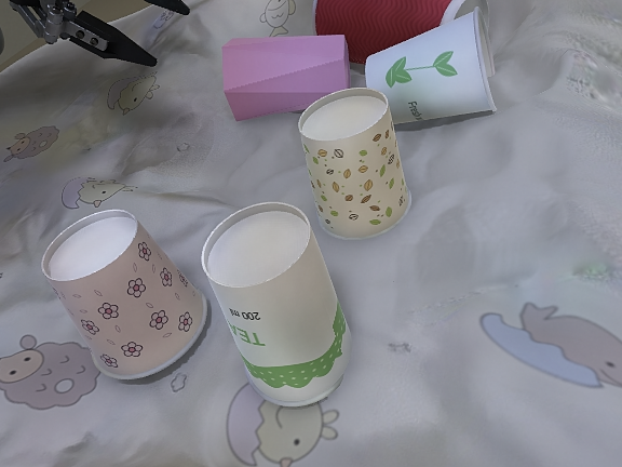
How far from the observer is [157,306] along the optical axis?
29.0 centimetres

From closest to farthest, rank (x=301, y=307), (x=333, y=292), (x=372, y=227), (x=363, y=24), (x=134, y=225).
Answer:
1. (x=301, y=307)
2. (x=333, y=292)
3. (x=134, y=225)
4. (x=372, y=227)
5. (x=363, y=24)

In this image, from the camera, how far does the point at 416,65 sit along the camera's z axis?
37.1 centimetres

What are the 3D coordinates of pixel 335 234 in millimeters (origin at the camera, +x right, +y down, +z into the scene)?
(15, 0, 343)

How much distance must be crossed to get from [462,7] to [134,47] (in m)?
0.247

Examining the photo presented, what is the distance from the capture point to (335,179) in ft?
1.023

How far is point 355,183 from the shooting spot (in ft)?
1.019

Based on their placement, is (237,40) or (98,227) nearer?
(98,227)

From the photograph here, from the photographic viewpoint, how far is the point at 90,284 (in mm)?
266

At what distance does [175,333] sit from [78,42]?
0.232 m

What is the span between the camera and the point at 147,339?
29.2cm

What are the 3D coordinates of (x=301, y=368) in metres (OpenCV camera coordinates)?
(-0.004, 0.062, 0.250)

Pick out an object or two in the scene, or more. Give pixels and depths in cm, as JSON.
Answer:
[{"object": "pink faceted plastic cup", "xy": [279, 71], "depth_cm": 43.2}, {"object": "leaf-patterned paper cup", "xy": [362, 197], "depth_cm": 31.6}, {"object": "white paper cup", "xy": [457, 50], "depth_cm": 35.6}, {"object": "pale pink patterned paper cup", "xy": [139, 327], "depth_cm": 28.7}]

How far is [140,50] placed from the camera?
39.9cm

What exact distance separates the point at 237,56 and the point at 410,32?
138 millimetres

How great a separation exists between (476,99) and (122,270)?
0.251 m

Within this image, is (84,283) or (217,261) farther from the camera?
(84,283)

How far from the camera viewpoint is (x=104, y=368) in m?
0.309
